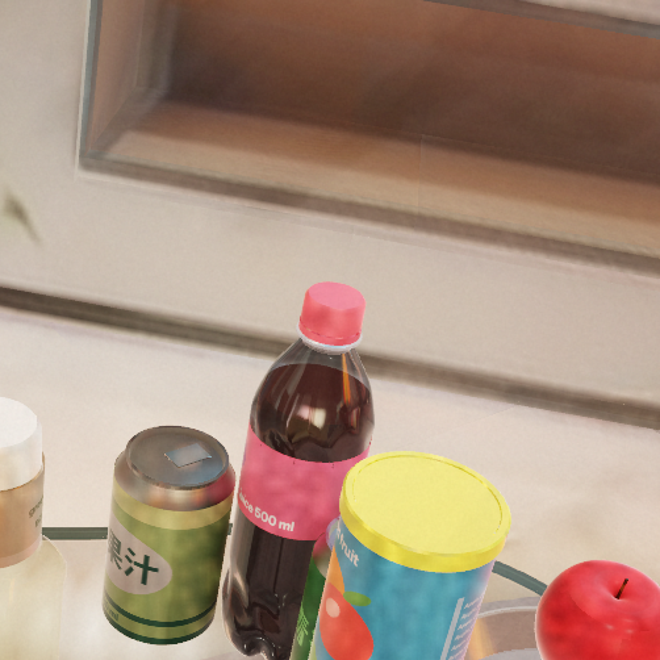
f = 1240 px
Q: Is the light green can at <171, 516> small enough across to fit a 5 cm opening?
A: No.
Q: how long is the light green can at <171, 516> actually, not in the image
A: Roughly 12.4 cm.
